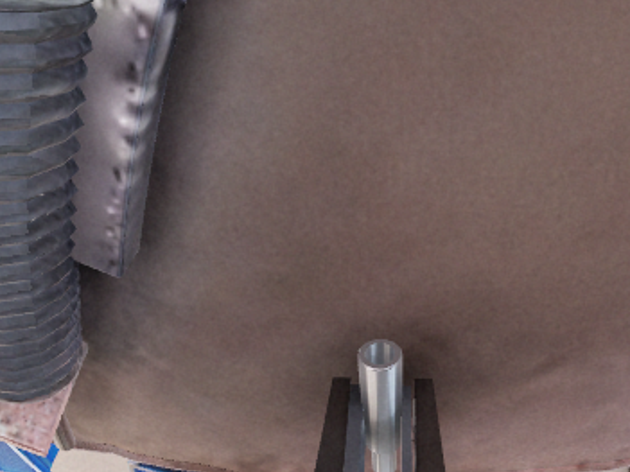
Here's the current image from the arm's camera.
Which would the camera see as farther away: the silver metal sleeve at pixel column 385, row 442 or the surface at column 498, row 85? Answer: silver metal sleeve at pixel column 385, row 442
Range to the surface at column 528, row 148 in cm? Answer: 8.7
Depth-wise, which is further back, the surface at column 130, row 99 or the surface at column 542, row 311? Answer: surface at column 542, row 311
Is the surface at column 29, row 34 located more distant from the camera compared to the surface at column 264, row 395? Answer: No
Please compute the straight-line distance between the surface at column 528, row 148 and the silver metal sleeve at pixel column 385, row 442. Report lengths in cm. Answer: 7.2
